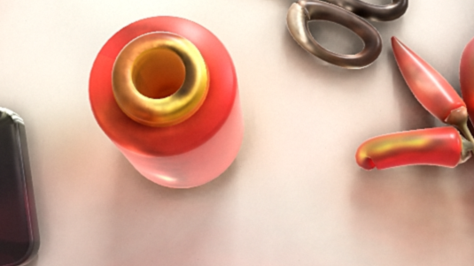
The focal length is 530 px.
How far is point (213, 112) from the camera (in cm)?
19.5
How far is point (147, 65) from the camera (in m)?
0.204
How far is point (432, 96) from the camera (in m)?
0.273
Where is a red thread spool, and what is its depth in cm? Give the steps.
Position in the image: (190, 112)
Edge pixels: (117, 147), (228, 51)
Size in pixels = √((228 - 117)² + (147 - 51)²) = 147 px
Physical size ≈ 5.5 cm
Distance = focal length · physical size / size in pixels = 530 · 5.5 / 147 = 19.8 cm
